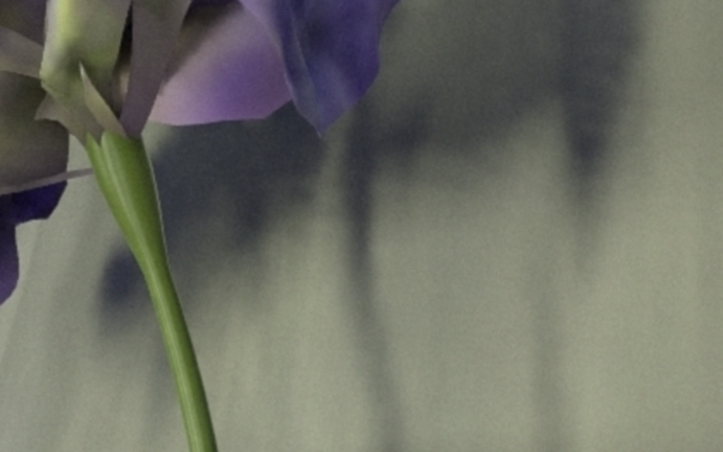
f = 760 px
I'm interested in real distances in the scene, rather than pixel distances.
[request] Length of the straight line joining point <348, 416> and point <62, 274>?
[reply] 134 mm
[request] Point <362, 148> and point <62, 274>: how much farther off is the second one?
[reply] 75 mm
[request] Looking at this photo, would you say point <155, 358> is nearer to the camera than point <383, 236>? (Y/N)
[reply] N
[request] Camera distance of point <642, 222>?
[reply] 124 mm
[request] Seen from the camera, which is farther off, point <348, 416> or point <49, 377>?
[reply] point <49, 377>
